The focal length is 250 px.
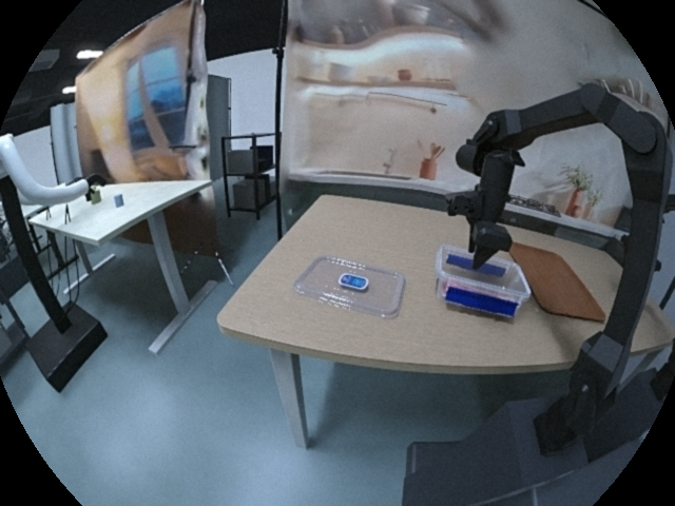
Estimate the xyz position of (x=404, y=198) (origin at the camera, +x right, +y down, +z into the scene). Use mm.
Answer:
(300, -243, 1062)

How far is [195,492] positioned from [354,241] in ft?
3.598

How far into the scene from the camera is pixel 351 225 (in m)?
0.774

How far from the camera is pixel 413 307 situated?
0.447 metres

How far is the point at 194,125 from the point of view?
121.2cm

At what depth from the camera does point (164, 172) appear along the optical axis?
1.394m

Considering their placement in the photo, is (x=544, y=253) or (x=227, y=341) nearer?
(x=544, y=253)

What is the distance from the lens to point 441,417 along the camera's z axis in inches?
34.11

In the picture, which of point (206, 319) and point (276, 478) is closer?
point (276, 478)

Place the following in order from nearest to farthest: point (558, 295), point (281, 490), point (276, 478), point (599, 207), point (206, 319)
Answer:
point (558, 295)
point (281, 490)
point (276, 478)
point (599, 207)
point (206, 319)

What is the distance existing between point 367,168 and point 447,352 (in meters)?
0.851

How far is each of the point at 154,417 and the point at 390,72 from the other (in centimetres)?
179.0

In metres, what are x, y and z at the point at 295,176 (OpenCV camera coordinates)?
(-0.190, -0.349, 1.083)

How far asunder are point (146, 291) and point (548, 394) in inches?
107.25

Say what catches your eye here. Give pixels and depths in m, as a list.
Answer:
- clear lid (323, 272): 0.515 m
- brown wooden tray (562, 295): 0.467 m
- clear plastic food container (503, 284): 0.501 m

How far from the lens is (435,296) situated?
1.563 ft

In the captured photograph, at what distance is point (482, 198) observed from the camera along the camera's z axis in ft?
1.200

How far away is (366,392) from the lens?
1004 mm
